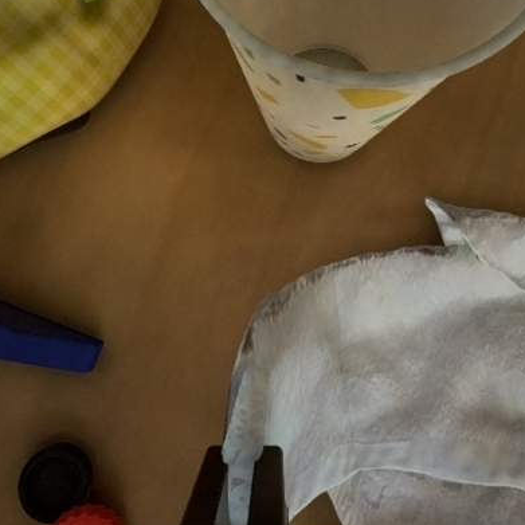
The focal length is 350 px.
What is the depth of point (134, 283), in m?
0.175
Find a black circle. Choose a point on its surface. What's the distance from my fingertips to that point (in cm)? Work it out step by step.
Where the fingertips would meet: at (244, 488), depth ~ 9.0 cm
Black circle: at (44, 471), depth ~ 16.0 cm
Ahead = object depth - fingertip depth = 16.0 - 9.0 = 7.0 cm
Right of the fingertips ~ -9.7 cm
Down from the fingertips ~ 4.7 cm
Straight-line distance = sqrt(ahead**2 + right**2 + down**2) = sqrt(7.0**2 + (-9.7)**2 + 4.7**2) = 12.9 cm
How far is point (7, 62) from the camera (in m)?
0.145
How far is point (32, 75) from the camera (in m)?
0.150
